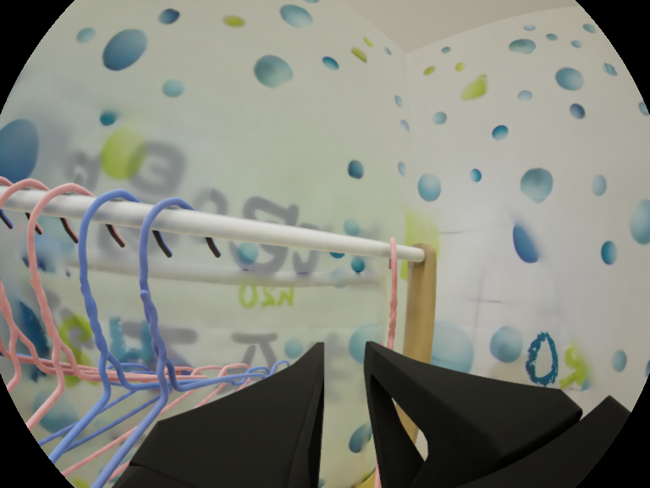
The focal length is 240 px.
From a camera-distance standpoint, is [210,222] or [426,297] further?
[426,297]

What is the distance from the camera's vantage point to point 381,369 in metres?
0.06

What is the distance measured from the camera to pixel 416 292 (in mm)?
206

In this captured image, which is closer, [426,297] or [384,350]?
[384,350]

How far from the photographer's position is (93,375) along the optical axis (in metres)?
0.07

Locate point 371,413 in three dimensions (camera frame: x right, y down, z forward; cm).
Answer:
(1.6, 5.9, 6.9)

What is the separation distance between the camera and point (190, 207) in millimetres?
109

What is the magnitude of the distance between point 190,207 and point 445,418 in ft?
0.42

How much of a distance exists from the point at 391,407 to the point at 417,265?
6.33 inches

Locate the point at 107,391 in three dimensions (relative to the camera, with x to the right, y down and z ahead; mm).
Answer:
(-104, 71, 66)

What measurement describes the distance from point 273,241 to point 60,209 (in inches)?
4.64

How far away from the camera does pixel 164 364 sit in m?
0.09

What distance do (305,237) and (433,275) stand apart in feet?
0.42

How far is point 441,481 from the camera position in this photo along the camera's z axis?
0.88 inches

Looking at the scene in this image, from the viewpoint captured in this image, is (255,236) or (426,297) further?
(426,297)

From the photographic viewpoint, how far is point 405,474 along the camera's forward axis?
0.147 ft

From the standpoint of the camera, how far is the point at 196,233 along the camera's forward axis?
10.7 centimetres
